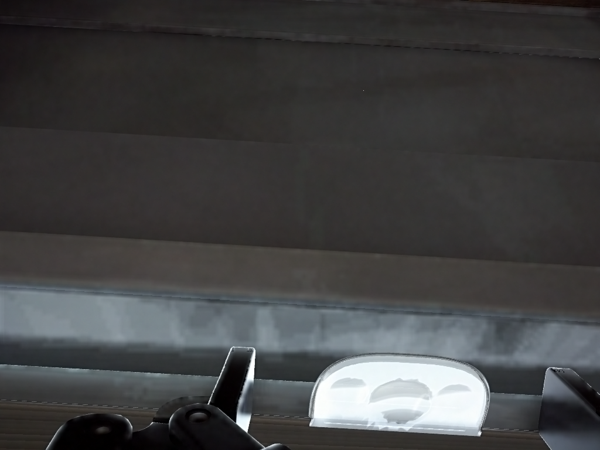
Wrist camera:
Query: Distance to the point at [170, 171] exceeds distance to the point at [481, 255] by how much? A rough figure will do. Reply in plain English.
Result: Close to 4 centimetres.
Query: Please tell me the depth of the point at [309, 238] as seen from the camera. A rough figure will do. Reply in plain English.
Result: 25 centimetres.
Query: distance the point at [481, 255] and the point at [170, 171]
A rough figure will do. Reply in plain English.
Result: I get 17 centimetres.
Query: farther from camera: the point at [213, 307] or the point at [164, 47]? Reply in plain English.
Result: the point at [164, 47]
